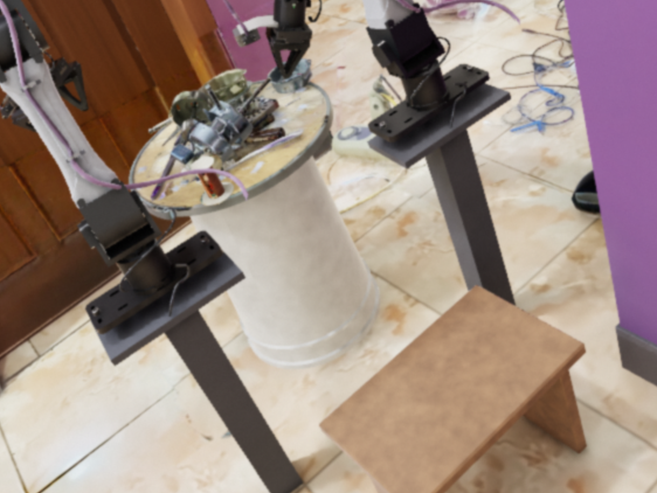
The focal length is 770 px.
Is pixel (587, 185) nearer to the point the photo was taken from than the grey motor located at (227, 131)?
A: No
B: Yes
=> A
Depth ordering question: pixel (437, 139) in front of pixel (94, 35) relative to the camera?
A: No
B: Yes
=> B
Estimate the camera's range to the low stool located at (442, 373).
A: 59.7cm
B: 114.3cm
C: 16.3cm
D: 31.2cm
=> B
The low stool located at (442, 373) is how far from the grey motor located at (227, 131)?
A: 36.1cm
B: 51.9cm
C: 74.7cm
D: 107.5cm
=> B
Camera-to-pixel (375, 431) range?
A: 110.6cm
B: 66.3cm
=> A
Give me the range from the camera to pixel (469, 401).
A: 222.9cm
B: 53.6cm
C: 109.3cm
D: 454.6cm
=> C
